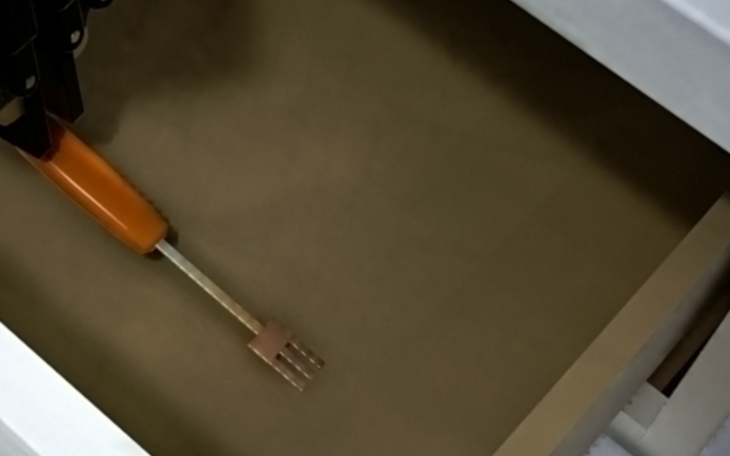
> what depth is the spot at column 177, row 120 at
Looks like 594 millimetres.
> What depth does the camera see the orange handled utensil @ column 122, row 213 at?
Looks like 530 millimetres.
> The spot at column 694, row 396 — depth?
Looks like 542 millimetres.
